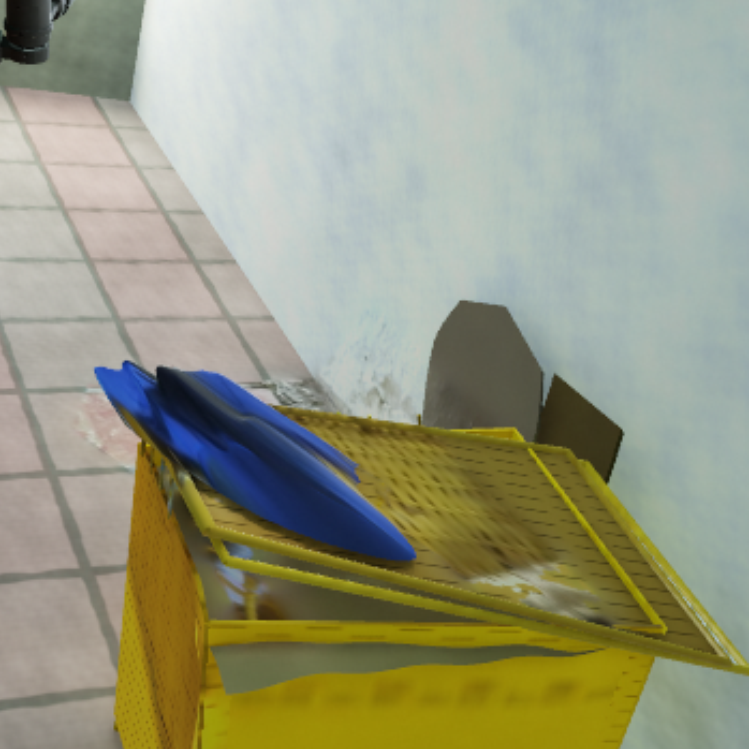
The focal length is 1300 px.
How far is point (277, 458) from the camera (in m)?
1.629
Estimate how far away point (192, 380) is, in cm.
168.0
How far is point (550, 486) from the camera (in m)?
1.909
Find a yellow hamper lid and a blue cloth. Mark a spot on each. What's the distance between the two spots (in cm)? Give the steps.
Yellow hamper lid: pixel (492, 509), depth ≈ 179.9 cm
Blue cloth: pixel (284, 473), depth ≈ 161.8 cm
Offset in the image plane ≈ 29.5 cm
Depth offset = 179.9 - 161.8 = 18.1 cm
Straight-line distance = sqrt(offset in the image plane^2 + depth offset^2) = sqrt(29.5^2 + 18.1^2) = 34.6 cm
